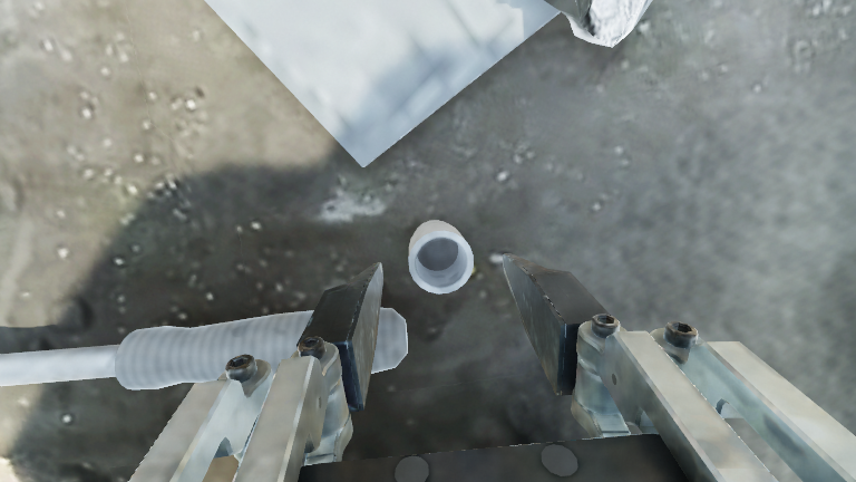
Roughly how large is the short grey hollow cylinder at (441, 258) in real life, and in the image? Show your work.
True size ≈ 3.4 cm
Opposite edges: (441, 220), (441, 293)
Size in pixels = 293 − 220 = 73 px
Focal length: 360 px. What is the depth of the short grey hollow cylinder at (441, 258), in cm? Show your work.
Depth = focal length × true size / size in pixels = 360 × 3.4 / 73 = 16.8 cm
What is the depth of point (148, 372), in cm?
16.0
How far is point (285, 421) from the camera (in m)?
0.05
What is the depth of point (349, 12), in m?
0.16
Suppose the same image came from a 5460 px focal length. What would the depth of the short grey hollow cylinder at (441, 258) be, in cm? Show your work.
Depth = focal length × true size / size in pixels = 5460 × 3.4 / 73 = 254.3 cm
